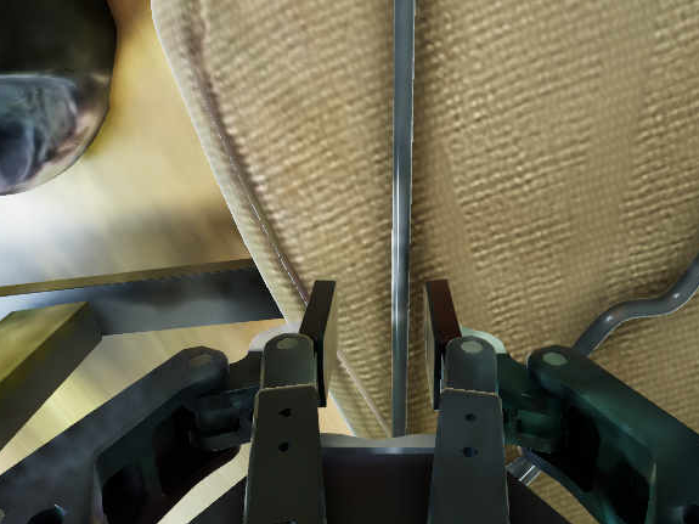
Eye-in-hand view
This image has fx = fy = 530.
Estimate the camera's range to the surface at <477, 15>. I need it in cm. about 15.1 cm
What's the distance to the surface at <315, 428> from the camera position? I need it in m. about 0.094 m
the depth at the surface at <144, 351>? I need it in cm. about 83.3 cm
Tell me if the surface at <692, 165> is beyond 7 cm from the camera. yes
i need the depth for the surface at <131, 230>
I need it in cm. about 74.0 cm
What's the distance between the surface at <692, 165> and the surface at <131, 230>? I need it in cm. about 70.5 cm
